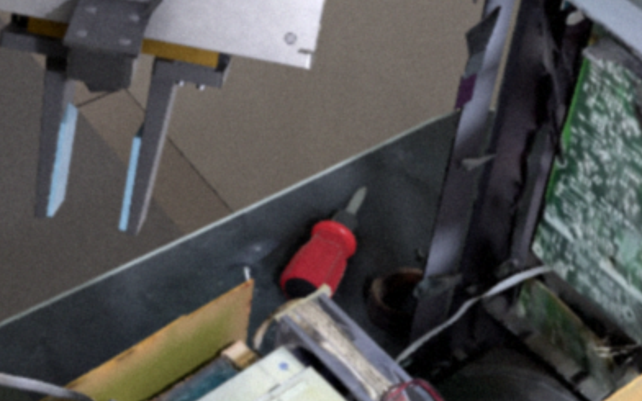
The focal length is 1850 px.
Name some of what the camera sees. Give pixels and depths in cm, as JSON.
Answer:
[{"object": "small brown tape roll", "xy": [398, 283], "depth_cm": 102.6}, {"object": "red handled screwdriver", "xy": [328, 251], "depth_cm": 101.3}]

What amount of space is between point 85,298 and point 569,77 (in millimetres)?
330

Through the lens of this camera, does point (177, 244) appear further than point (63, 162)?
Yes

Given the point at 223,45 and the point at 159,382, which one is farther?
the point at 159,382

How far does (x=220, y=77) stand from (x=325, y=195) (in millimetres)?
381

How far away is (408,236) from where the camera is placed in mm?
1062

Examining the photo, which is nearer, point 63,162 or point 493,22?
point 63,162

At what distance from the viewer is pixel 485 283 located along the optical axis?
0.934m

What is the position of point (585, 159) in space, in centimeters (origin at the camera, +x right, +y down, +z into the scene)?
(11.9, -1.8, 82.8)

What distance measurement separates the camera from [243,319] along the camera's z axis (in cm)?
77.5

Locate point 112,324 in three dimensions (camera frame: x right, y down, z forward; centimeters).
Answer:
(-11.3, 6.8, 100.2)

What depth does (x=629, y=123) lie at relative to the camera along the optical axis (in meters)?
0.794

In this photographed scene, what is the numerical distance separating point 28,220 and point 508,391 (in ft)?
2.115

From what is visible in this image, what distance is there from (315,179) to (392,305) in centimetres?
10.2

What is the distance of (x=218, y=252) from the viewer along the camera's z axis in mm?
1042

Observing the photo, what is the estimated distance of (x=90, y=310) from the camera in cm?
100.7

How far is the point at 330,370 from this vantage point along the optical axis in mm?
775

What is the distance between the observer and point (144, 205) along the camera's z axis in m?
0.727
